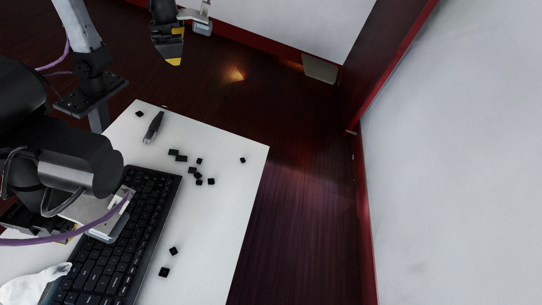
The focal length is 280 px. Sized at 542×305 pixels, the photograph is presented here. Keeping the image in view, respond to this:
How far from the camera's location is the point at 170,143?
0.802 meters

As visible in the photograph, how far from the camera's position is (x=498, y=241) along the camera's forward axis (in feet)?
2.797

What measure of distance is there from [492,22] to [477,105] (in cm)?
38.0

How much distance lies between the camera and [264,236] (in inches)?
59.46

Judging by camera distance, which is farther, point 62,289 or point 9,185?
point 62,289

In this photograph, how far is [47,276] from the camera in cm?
50.7

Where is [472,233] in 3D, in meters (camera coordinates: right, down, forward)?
(0.678, 0.272, 0.948)

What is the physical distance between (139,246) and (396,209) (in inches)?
48.22

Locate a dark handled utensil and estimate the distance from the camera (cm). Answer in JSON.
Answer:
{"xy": [149, 135], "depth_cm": 77.9}

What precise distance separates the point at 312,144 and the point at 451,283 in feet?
4.266

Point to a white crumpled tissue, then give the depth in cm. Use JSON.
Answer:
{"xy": [24, 285], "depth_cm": 48.2}

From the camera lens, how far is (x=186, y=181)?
0.735 m

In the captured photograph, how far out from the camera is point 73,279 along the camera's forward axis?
51.5 cm

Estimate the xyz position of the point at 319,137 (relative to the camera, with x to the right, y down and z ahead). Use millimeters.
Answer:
(378, -118, 2199)

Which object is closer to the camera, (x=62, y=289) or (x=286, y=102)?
(x=62, y=289)

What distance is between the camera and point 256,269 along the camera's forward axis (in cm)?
138.1

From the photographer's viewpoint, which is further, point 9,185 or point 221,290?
point 221,290

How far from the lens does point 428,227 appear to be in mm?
1152

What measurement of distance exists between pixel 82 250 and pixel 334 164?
171.2cm
